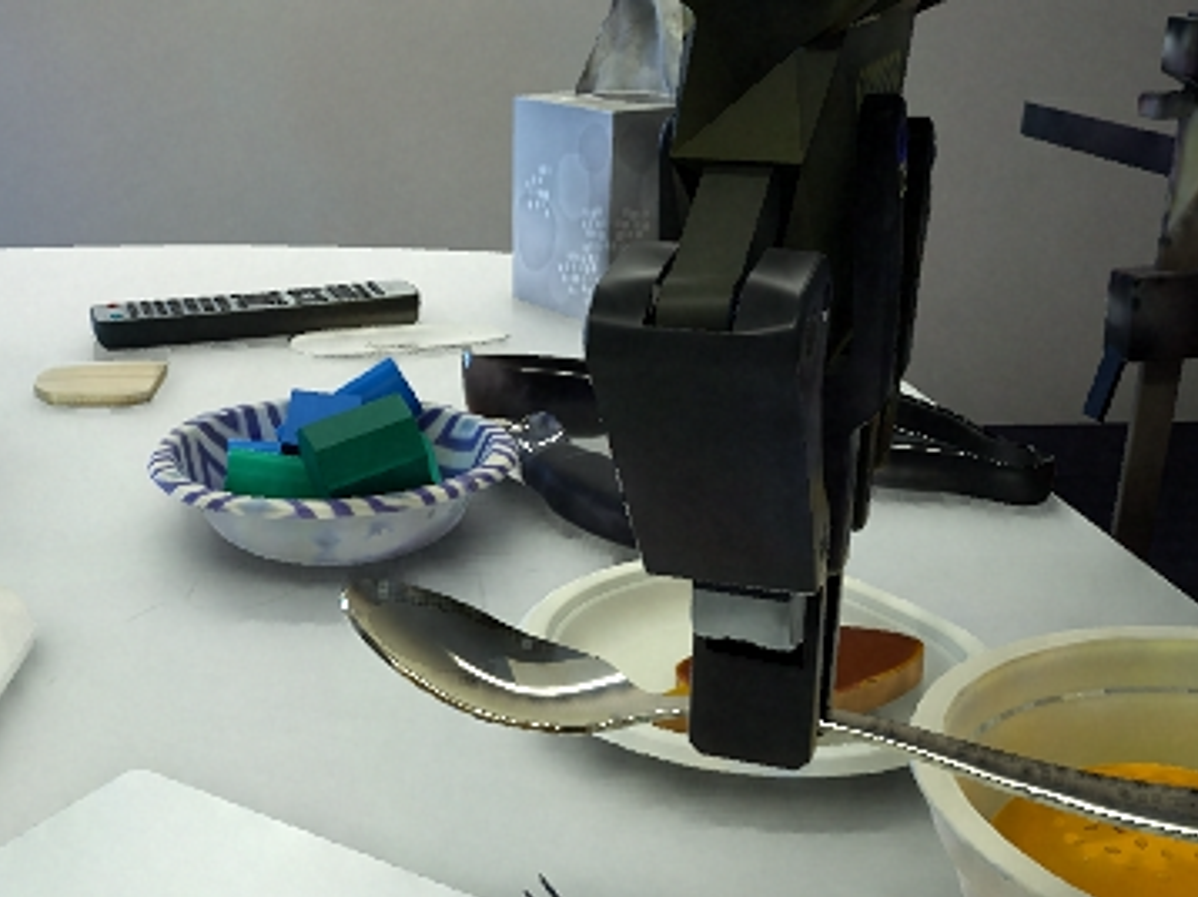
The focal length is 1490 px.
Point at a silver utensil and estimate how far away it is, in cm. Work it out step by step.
Pixel: (436, 647)
Opposite edges: (341, 607), (630, 726)
Apparent size = √((630 - 341)² + (726 - 607)²) = 313 px
Physical size ≈ 6.0 cm
Depth = focal length × physical size / apparent size = 1490 × 6.0 / 313 = 28.6 cm
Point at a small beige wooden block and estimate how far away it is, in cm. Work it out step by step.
Pixel: (88, 386)
Opposite edges: (34, 384), (163, 384)
Apparent size = 163 - 34 = 129 px
Physical size ≈ 7.0 cm
Depth = focal length × physical size / apparent size = 1490 × 7.0 / 129 = 80.9 cm
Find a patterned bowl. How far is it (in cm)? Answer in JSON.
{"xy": [262, 527], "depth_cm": 56.2}
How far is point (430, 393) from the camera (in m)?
0.804
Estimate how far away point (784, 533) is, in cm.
20.9
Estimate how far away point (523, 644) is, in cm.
30.1
